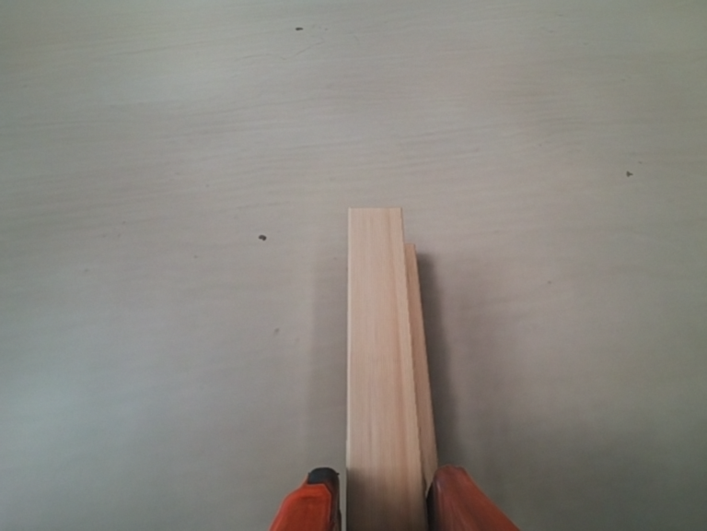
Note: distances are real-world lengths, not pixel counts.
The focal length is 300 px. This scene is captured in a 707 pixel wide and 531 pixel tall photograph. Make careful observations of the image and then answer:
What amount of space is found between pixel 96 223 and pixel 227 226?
0.229 ft

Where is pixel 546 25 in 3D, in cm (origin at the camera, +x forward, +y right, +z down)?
(22.7, 14.8, -18.4)

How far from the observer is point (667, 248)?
0.147 meters

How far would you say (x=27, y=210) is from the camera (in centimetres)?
15.9

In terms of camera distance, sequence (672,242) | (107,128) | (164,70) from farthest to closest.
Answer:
1. (164,70)
2. (107,128)
3. (672,242)

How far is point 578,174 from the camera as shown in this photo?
0.167 m

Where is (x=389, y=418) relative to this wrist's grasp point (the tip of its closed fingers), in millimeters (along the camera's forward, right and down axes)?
(3, 1, -17)

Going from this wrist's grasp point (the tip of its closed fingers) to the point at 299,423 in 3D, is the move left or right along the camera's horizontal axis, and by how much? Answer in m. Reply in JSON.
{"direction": "left", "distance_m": 0.028}

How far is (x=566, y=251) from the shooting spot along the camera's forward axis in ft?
0.482

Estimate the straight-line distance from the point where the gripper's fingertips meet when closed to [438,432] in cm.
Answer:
5.8

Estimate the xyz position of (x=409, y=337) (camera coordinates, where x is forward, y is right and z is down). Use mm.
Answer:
(76, 14, 19)

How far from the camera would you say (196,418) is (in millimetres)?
117

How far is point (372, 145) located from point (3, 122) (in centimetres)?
23.4

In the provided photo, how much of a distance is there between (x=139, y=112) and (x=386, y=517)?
245 mm

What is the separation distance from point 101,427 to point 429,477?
126 millimetres

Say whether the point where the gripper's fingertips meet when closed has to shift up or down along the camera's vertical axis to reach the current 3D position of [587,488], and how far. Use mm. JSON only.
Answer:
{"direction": "down", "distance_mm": 28}

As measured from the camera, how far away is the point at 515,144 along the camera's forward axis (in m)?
0.177

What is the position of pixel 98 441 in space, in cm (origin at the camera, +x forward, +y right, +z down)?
(11.4, -9.9, 6.8)

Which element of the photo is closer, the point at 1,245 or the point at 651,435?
the point at 651,435

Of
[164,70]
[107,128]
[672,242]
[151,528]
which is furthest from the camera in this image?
[164,70]

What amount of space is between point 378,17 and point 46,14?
267 millimetres

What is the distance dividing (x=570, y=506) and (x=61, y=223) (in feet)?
0.853

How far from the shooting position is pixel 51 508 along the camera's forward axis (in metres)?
0.106

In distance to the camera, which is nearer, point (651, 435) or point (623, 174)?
point (651, 435)

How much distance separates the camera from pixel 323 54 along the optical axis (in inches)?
8.40

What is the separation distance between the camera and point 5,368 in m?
0.126

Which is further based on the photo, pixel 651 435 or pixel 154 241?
pixel 154 241
